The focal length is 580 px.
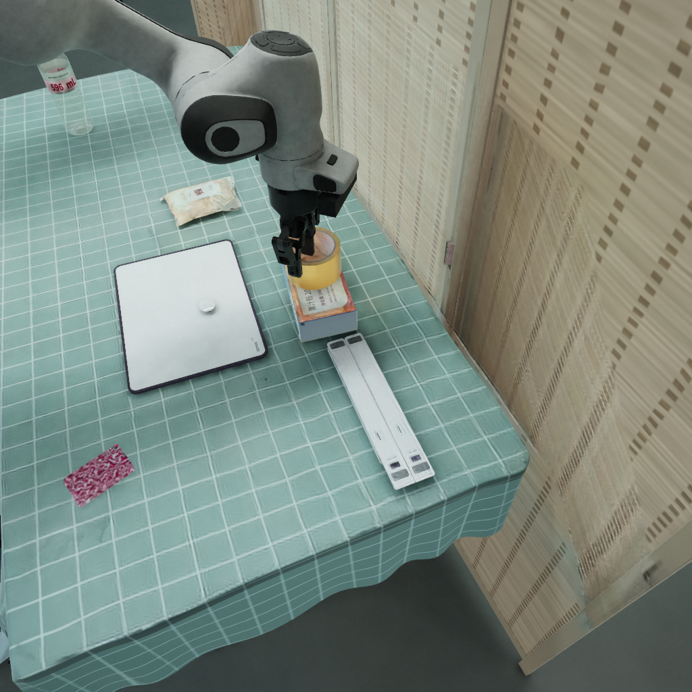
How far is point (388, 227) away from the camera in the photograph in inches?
44.78

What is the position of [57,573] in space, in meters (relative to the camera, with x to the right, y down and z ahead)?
(-0.369, 0.290, 0.739)

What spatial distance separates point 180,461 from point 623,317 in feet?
1.987

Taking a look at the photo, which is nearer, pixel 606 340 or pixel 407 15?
pixel 606 340

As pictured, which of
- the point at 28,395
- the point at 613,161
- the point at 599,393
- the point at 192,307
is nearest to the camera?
the point at 613,161

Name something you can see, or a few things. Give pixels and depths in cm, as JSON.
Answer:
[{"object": "clear water bottle", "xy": [70, 116], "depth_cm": 131.9}, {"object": "long white bar", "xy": [355, 361], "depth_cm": 91.1}, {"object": "white rectangular board", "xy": [162, 347], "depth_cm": 95.5}, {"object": "small pink card", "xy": [101, 481], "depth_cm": 81.6}]

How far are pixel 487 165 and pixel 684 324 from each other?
331mm

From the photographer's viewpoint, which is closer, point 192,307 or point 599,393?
point 599,393

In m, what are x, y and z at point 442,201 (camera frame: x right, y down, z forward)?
(0.148, -0.222, 0.887)

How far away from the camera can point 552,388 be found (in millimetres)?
753

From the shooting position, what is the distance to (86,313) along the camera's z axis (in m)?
1.015

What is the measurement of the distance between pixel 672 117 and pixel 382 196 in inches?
27.26

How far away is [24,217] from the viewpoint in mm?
1183

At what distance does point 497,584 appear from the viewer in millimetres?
1251

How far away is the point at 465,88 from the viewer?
72.1 cm

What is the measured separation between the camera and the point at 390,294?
1021 millimetres

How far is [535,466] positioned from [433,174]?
47.2 centimetres

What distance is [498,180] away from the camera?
28.52 inches
